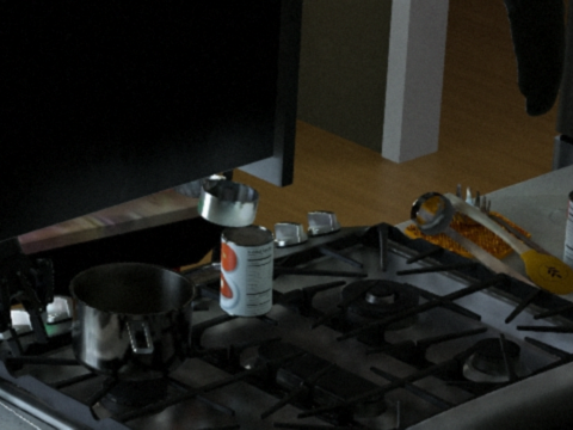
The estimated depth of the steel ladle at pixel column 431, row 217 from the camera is 4.64 m.
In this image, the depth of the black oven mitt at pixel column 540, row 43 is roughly 4.19 m.
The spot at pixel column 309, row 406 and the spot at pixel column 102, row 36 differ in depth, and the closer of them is the spot at pixel column 102, row 36.
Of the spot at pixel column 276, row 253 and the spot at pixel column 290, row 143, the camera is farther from the spot at pixel column 276, row 253.
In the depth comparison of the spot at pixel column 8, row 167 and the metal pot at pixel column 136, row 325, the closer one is the spot at pixel column 8, row 167.
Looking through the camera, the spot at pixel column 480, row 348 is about 4.17 m away.
